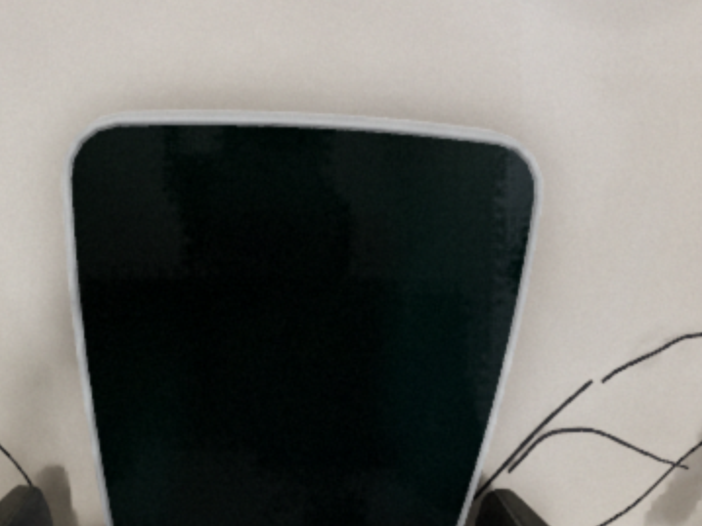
How far is the smartphone at 298,431 away from the spot at pixel 106,341? Reply in plain English.
Answer: 4cm or so.
Find the depth of the spot at pixel 523,57. Reply in plain English.
Answer: I'd estimate 9cm.
Depth to the spot at pixel 656,327, please. Reply in plain English.
Answer: Roughly 11cm.
